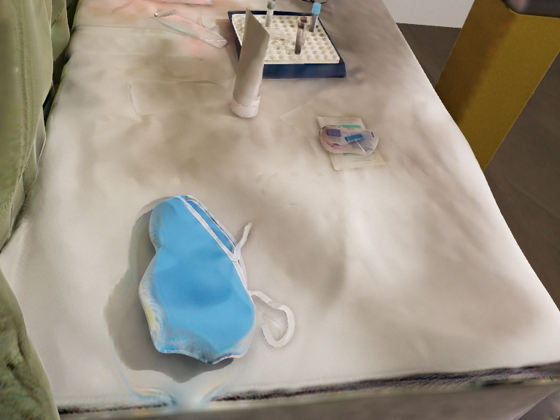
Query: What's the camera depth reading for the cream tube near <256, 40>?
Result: about 66.3 centimetres
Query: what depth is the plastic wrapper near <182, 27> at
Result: about 87.5 centimetres
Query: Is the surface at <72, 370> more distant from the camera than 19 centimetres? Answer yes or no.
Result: yes
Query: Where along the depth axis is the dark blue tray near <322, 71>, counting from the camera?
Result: about 84.1 centimetres
